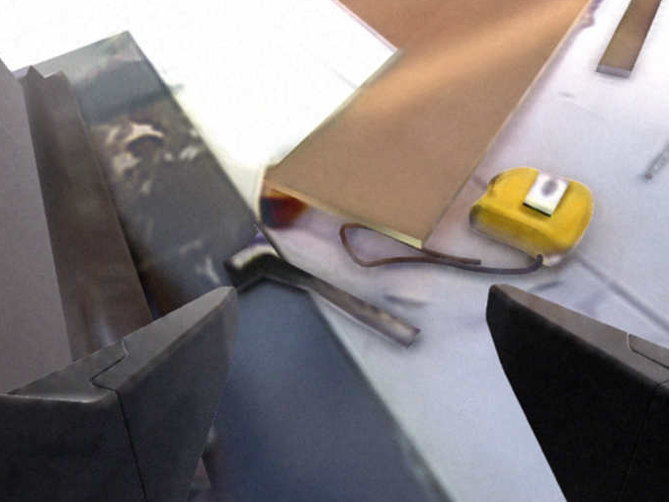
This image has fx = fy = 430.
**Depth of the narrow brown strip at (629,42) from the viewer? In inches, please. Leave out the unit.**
16.8

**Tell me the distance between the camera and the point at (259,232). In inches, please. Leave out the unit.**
13.2

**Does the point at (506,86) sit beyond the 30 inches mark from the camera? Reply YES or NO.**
NO.

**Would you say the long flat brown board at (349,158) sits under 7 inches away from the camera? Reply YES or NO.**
NO.

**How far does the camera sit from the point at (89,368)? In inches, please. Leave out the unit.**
2.6

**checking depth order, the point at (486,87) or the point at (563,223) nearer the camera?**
point at (563,223)

